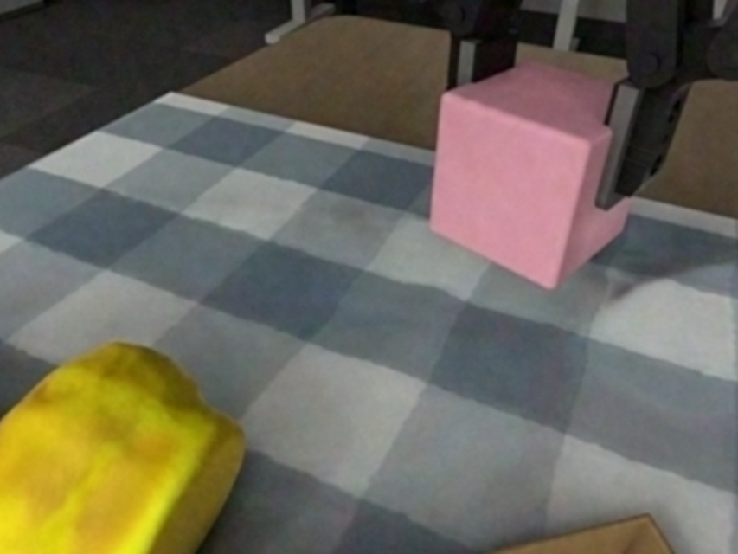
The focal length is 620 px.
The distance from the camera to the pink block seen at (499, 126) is 0.173 metres.
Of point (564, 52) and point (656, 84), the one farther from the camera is point (564, 52).
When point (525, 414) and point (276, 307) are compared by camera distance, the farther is point (276, 307).
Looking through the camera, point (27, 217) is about 0.319 metres away.
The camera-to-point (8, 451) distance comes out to 0.143 metres.
